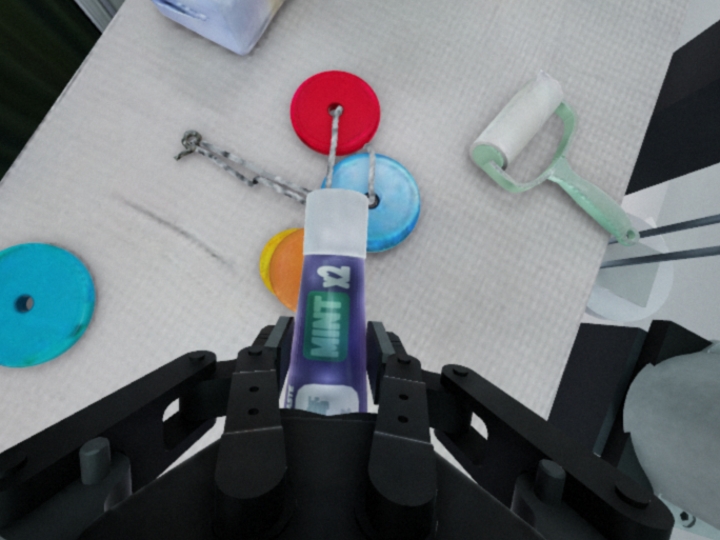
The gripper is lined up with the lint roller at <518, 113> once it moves 187 millimeters right and 158 millimeters up.
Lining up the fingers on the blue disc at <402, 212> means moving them 73 millimeters right and 60 millimeters up.
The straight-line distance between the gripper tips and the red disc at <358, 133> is 251 millimeters.
